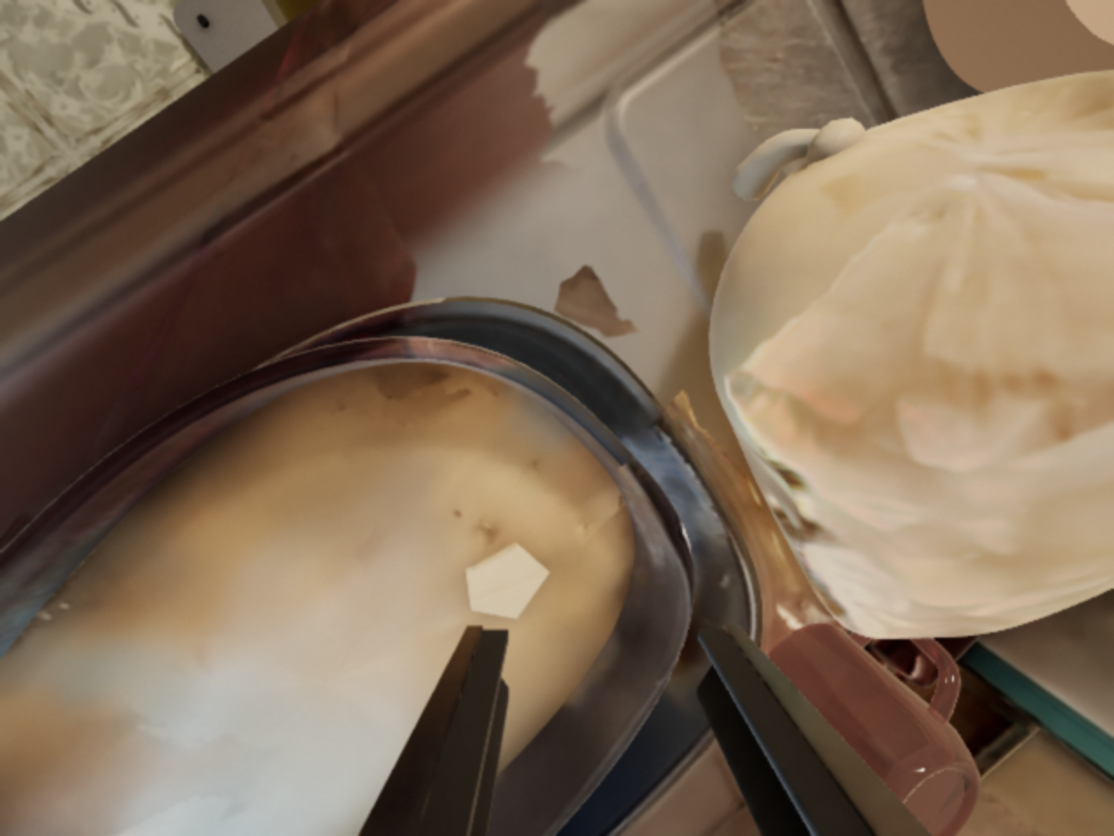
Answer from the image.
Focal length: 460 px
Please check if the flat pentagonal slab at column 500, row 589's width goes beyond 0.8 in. yep
